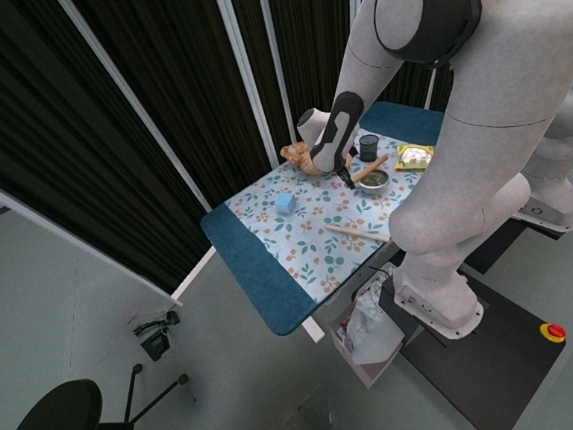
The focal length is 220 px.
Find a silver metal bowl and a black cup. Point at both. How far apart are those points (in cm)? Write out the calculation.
Silver metal bowl: at (372, 176), depth ≈ 99.0 cm
Black cup: at (369, 151), depth ≈ 105.0 cm
Gap across the image ≈ 13.2 cm
Depth gap = 105.0 - 99.0 = 6.0 cm
Total distance = √(gap across the image² + depth gap²) = √(13.2² + 6.0²) = 14.5 cm
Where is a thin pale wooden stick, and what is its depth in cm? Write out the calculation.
Pixel: (362, 234)
Edges: (326, 226), (389, 240)
Size in the image = √((389 - 326)² + (240 - 226)²) = 65 px
True size ≈ 23.2 cm
Depth = focal length × true size / size in the image = 220 × 23.2 / 65 = 78.5 cm
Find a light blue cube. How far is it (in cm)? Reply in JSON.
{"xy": [285, 206], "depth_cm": 95.7}
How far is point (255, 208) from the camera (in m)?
1.067
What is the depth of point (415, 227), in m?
0.371
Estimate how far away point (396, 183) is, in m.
0.964
